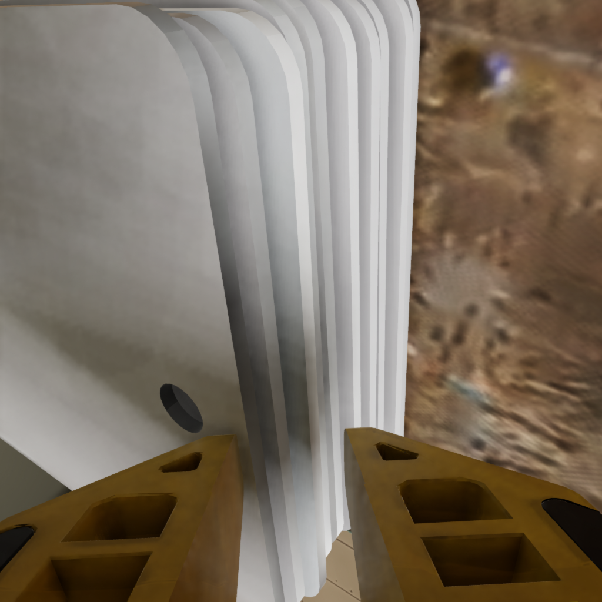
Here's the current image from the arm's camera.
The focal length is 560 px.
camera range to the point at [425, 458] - 7.8 cm
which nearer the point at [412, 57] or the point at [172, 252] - the point at [172, 252]
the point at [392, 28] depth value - 9.8 cm
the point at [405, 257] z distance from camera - 12.2 cm
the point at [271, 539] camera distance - 10.8 cm
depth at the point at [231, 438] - 8.9 cm
